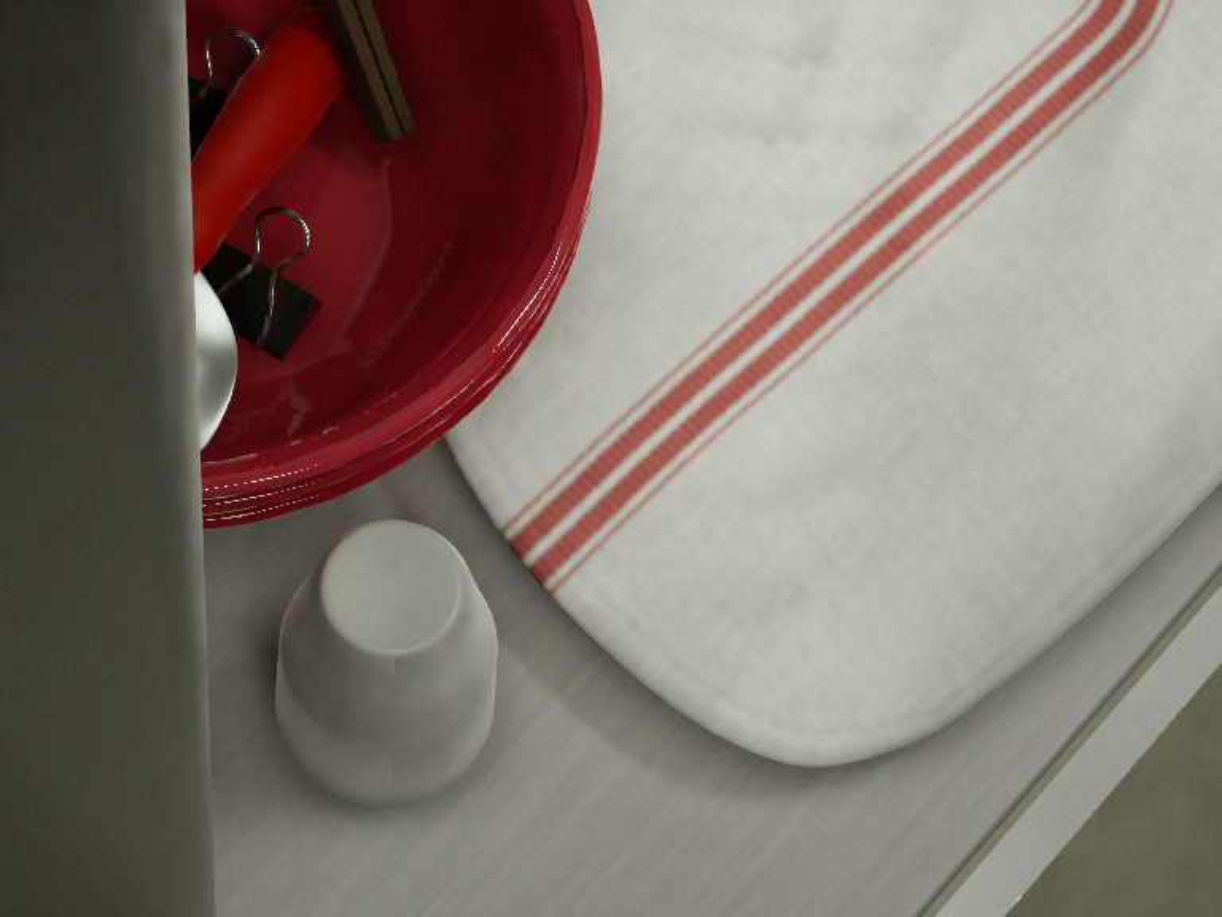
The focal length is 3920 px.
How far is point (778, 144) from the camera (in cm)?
77.5
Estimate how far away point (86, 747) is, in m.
0.345
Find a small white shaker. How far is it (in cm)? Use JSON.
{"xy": [400, 651], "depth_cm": 68.6}
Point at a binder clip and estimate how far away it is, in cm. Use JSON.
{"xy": [264, 306], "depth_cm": 75.6}
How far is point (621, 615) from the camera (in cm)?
74.3
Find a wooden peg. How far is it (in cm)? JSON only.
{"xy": [384, 97], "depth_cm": 76.1}
